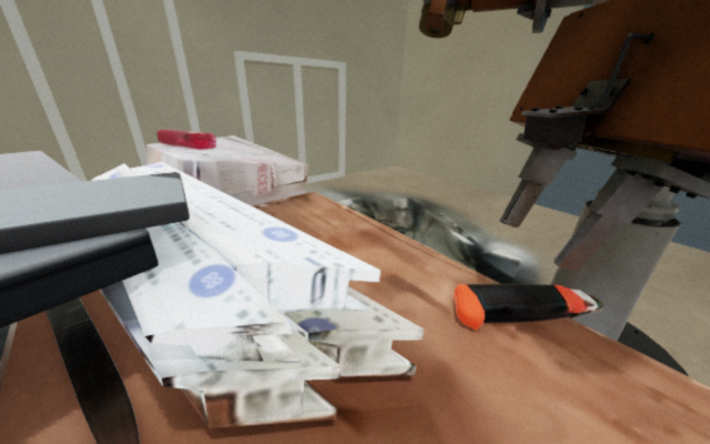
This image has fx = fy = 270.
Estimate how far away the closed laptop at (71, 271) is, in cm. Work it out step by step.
Actual size ≈ 2.7 cm
Opposite edges: (60, 243), (81, 296)
Size in the image = sqrt((81 - 60)^2 + (296 - 243)^2) = 57 px
Depth = focal length * actual size / size in the image = 270 * 2.7 / 57 = 12.8 cm
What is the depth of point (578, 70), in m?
0.190
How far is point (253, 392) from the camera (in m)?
0.136
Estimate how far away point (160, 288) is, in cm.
14.8
